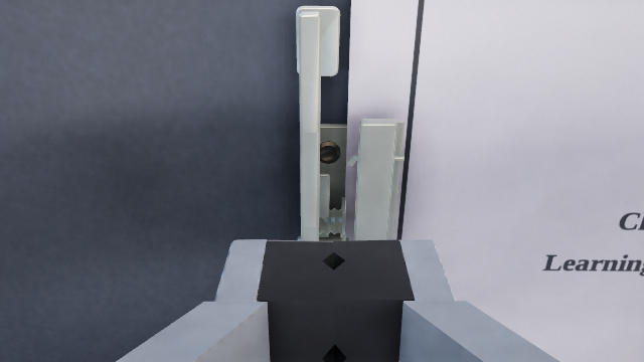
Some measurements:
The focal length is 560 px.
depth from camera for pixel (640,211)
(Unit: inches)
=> 6.7 inches from the camera.
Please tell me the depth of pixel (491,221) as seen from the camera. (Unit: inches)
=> Maybe 6.7 inches.
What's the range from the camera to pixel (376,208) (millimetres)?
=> About 152 millimetres.
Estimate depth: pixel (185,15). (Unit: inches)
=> Looks like 5.6 inches.
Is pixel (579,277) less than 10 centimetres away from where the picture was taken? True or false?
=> False
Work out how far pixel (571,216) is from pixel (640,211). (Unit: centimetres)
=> Estimated: 2.1 centimetres.
